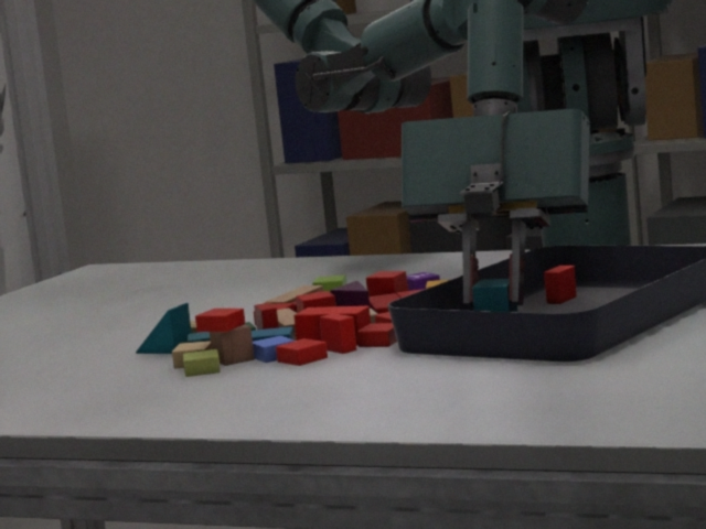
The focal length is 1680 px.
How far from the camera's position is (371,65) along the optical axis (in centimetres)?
157.5

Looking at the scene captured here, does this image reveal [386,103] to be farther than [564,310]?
Yes

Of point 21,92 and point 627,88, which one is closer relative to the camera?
point 627,88

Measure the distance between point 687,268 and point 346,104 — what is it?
43.5 cm

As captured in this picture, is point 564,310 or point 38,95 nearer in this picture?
point 564,310

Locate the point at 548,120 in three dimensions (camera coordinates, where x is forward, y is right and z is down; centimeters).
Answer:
(137.0, 16.0, -11.7)

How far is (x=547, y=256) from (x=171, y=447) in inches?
20.20

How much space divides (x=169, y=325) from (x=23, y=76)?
0.678 m

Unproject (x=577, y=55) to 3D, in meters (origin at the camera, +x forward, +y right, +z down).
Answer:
(1.848, 0.247, -0.230)

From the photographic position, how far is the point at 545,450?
3.464 feet

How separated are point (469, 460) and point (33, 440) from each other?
336mm

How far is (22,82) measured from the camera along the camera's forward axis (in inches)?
79.39

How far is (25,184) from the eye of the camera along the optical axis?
6.720 feet

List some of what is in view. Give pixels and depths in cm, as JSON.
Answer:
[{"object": "wood block", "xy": [239, 352], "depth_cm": 138.3}, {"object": "teal block", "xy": [169, 324], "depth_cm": 144.3}, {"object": "blue block", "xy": [263, 348], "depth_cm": 137.2}, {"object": "lime block", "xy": [191, 367], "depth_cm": 135.3}, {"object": "small red block", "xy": [343, 332], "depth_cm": 137.4}, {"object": "red rectangular block", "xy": [564, 278], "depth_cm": 147.7}]

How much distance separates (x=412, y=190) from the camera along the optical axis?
1400 millimetres

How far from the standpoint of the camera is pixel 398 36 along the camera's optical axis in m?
1.546

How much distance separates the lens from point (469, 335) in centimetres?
130.9

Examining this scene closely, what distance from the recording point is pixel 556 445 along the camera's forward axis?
41.45 inches
